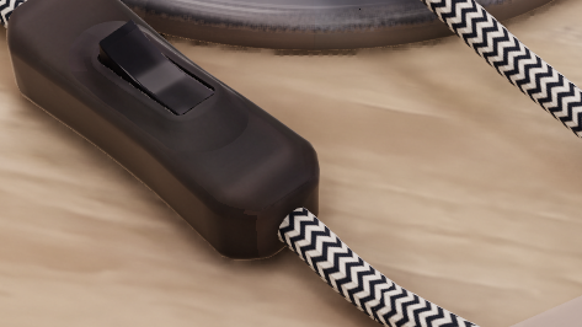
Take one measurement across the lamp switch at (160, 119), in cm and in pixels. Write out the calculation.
Real size ≈ 2.2 cm
Edges: (122, 167), (202, 67)
Size in the image = √((202 − 122)² + (167 − 67)²) = 128 px
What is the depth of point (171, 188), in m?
0.387
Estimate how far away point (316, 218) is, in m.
0.381
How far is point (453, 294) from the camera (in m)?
0.382
